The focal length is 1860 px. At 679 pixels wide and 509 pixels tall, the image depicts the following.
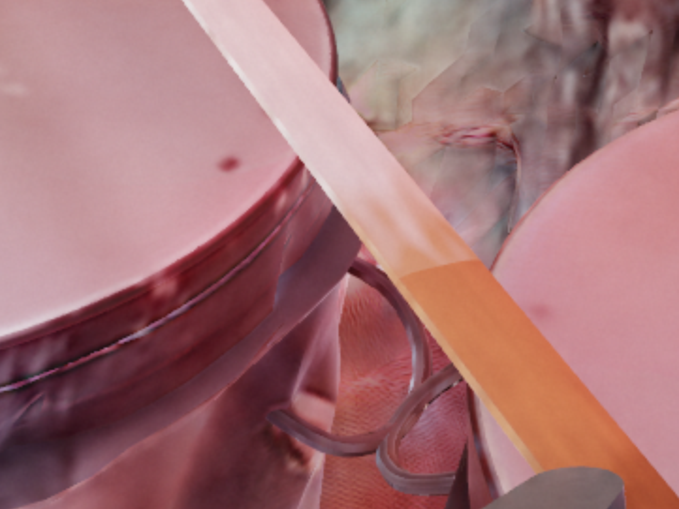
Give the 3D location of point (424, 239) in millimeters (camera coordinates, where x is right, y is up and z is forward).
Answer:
(22, 4, 480)

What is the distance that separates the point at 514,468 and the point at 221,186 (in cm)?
15.3

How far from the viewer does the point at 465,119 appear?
3.582 feet

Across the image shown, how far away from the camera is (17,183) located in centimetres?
60.6

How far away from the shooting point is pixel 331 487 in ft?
4.28

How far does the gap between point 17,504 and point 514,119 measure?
0.59 meters

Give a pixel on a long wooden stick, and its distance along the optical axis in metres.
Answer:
[354,177], 0.502 metres

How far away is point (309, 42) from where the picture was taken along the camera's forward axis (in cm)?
68.8

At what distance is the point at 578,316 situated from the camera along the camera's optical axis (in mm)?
570

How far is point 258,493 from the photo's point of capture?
0.68m

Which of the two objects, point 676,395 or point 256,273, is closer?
point 676,395

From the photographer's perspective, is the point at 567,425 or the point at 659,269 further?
the point at 659,269

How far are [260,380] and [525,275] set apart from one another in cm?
11.4

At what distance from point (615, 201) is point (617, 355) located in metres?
0.08

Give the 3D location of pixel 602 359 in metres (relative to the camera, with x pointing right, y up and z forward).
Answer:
(0.078, -0.031, 0.554)

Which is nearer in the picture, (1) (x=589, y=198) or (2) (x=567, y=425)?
(2) (x=567, y=425)

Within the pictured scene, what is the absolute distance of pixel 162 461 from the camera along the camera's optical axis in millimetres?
623

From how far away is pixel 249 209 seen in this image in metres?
0.60
